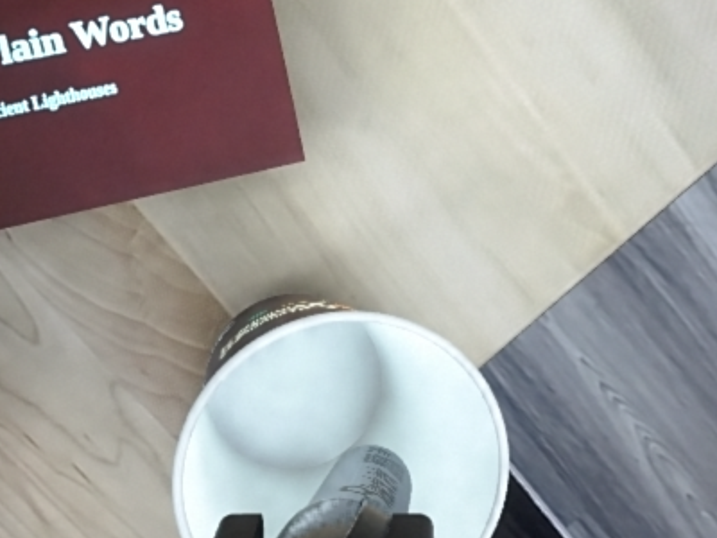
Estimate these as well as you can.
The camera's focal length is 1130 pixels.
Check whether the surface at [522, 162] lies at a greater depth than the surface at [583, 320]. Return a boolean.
false

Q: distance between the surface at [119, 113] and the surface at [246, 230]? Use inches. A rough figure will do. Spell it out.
three inches

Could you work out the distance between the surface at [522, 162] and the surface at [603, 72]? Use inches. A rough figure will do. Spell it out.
two inches

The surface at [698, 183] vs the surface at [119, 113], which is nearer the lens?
the surface at [119, 113]

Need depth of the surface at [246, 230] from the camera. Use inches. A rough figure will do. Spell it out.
fifteen inches

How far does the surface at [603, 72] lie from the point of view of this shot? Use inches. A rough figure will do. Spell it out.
sixteen inches

